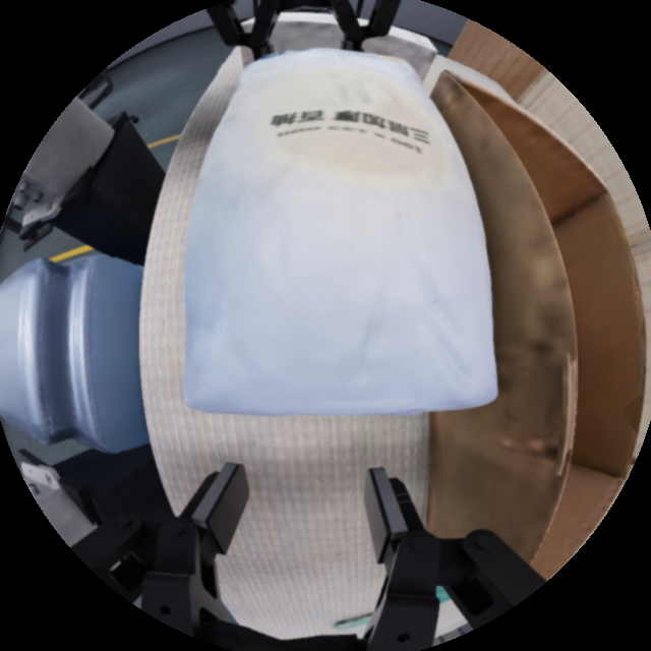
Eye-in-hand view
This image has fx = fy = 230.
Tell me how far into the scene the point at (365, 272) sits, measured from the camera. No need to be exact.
Maybe 0.06 m.
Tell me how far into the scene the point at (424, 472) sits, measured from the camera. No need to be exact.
Maybe 0.15 m.
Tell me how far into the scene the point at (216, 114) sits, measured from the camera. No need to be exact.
Maybe 0.17 m.
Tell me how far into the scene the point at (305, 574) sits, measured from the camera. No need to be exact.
Maybe 0.13 m.
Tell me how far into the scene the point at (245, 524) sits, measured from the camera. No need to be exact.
Maybe 0.13 m.
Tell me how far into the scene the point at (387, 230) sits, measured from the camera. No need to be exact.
Maybe 0.06 m.
